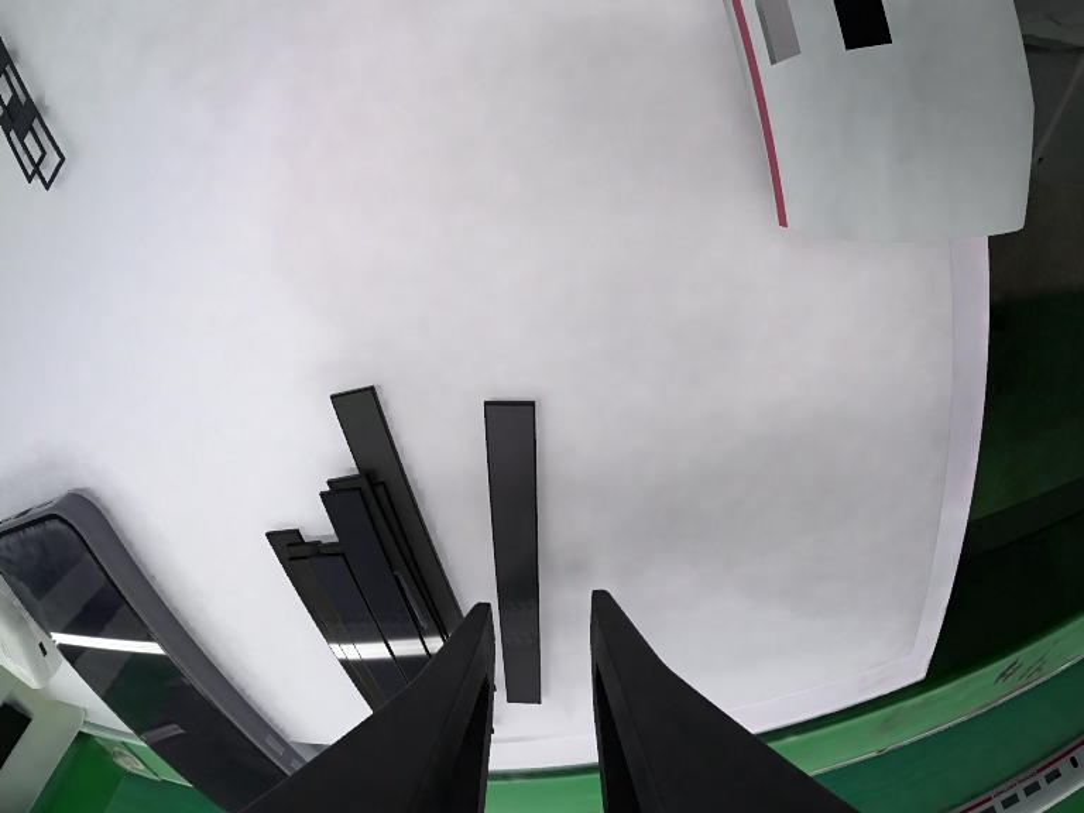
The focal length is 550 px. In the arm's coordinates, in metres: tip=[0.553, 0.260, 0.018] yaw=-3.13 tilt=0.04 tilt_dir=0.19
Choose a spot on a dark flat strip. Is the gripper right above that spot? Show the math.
Dark flat strip: pixel (383, 452)
Spot straight below the gripper: (542, 595)
Gap right in the image ≈ -0.030 m
Gap up in the image ≈ 0.037 m
Image right, in the arm's axes = (cos(yaw), sin(yaw)) = (cos(-3.13), sin(-3.13)) = (-1.000, -0.012)
Image up, in the arm's axes = (-sin(yaw), cos(yaw)) = (0.012, -1.000)
Move = gap right × image right + gap up × image up = -0.030 × (-1.000, -0.012) + 0.037 × (0.012, -1.000) = (0.030, -0.037) m
New position = tip + move = (0.553, 0.260) + (0.030, -0.037) = (0.583, 0.223) m
Distance to move = √(0.030² + (-0.037)²) = 0.048 m
Lined up (within 0.02 m)? 0.048 ≥ 0.02, so no
